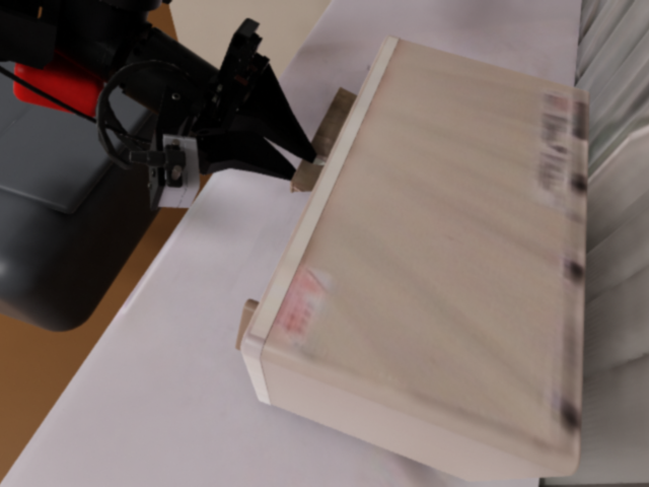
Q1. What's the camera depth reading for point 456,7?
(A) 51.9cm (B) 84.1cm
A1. (B)

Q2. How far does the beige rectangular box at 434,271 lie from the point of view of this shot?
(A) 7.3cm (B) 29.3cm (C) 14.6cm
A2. (B)

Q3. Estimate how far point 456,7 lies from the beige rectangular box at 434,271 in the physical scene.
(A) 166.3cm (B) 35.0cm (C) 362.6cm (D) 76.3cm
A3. (D)

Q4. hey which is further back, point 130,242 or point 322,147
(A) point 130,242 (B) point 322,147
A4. (A)

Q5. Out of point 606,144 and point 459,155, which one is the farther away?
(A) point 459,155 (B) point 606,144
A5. (B)

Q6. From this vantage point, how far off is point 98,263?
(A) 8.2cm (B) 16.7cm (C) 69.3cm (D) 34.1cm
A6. (C)

